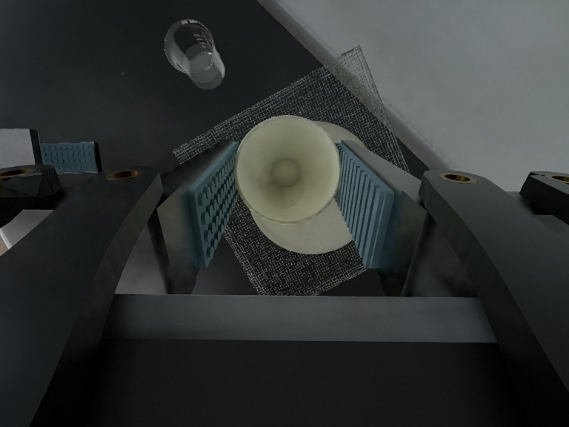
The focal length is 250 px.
i need the depth for the clear glass beaker seen at (x=207, y=70)
Answer:
26.9 cm
More than 10 cm between the camera and the cream ceramic crucible seen at (x=277, y=163)? Yes or no?
Answer:
Yes
Please tell me the depth of the surface at (x=61, y=234) as seen from the camera.
Answer:
2.6 cm
If I drew a straight line from the cream ceramic crucible seen at (x=277, y=163) to the clear glass beaker seen at (x=207, y=70), how long would it be?
Answer:
20.1 cm
